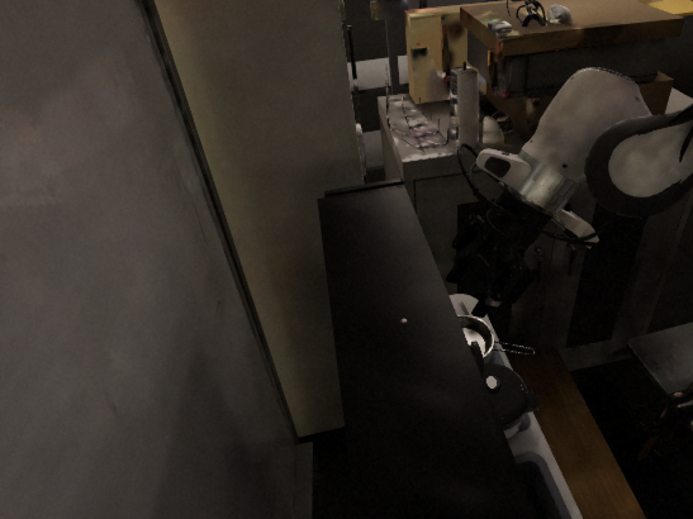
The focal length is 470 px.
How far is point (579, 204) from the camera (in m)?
1.398
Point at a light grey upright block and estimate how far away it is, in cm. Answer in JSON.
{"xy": [461, 104], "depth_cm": 117.8}
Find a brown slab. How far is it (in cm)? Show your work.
Position in the image: (642, 23)
Endpoints: (471, 32), (671, 13)
Apparent span = √((671 − 471)² + (32 − 13)²) = 201 px
Physical span ≈ 49.3 cm
Depth = focal length × physical span / apparent span = 470 × 49.3 / 201 = 115.3 cm
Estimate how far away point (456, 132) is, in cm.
122.3
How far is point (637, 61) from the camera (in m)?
1.193
